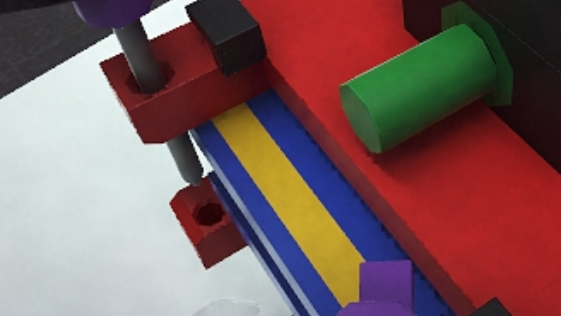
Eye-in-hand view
- How far back from the lens is point (158, 77)?
A. 11.3 cm B. 32.7 cm C. 19.2 cm D. 6.6 cm
- C
- How far is point (377, 57) from me, looking through this camera?
A. 6.3 cm B. 9.0 cm C. 18.6 cm D. 12.9 cm
- C
- If you measured from the camera, would the green cylinder at (448, 86) or point (120, 226) be closer?
A. point (120, 226) B. the green cylinder at (448, 86)
- B
- Say the depth of point (466, 239).
A. 15.0 cm B. 50.7 cm C. 27.6 cm
- A
